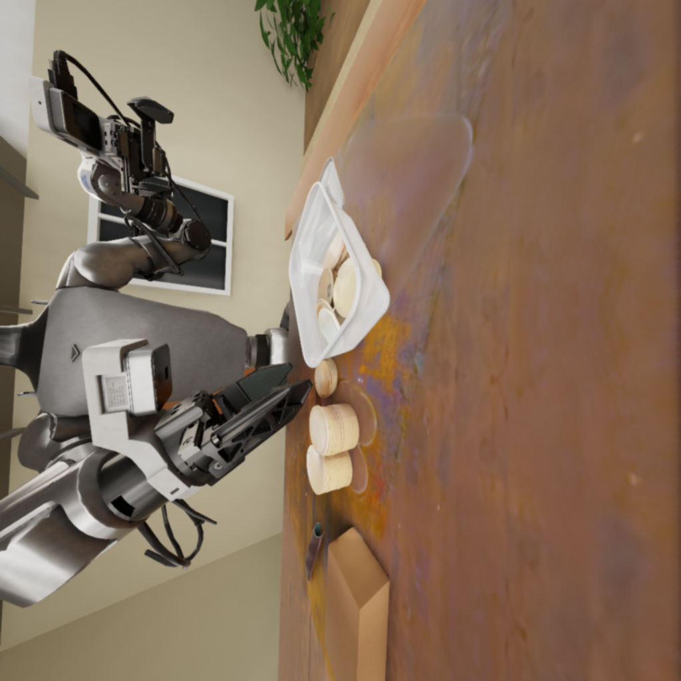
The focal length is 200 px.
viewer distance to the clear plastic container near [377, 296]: 161 millimeters.
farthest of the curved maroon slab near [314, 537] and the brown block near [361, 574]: The curved maroon slab.
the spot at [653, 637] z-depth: 67 millimeters.
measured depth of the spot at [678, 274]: 66 millimeters.
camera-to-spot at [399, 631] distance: 160 millimeters.
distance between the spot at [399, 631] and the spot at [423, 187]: 344 millimeters.
